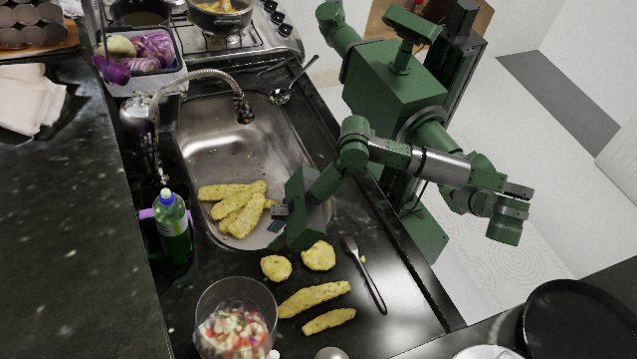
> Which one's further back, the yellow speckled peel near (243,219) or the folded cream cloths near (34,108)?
The yellow speckled peel sits farther back.
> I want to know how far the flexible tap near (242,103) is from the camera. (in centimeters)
Looks like 108.2 cm.
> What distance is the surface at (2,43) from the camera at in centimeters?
Looks like 107.7 cm.
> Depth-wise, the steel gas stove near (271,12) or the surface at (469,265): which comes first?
Closer: the steel gas stove near (271,12)
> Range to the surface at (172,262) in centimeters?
About 106.0 cm from the camera.
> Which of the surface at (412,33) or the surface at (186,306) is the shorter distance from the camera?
The nearer one is the surface at (186,306).
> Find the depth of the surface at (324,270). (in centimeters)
Maybe 111.6 cm.
